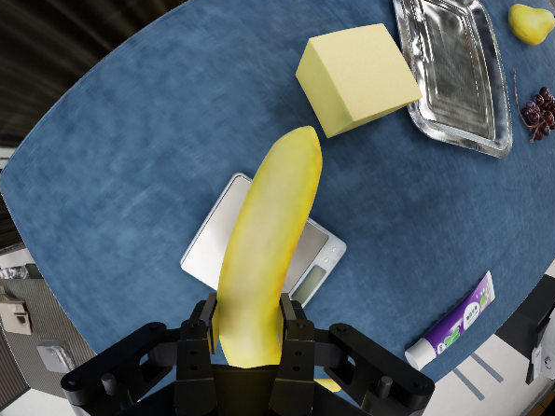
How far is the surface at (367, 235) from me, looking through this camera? 250 mm
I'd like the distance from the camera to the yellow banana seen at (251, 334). 131 mm
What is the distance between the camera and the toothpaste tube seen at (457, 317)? 251 mm
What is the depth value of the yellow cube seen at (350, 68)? 165 mm
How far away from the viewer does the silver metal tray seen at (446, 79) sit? 242 mm
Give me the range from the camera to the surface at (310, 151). 130 mm
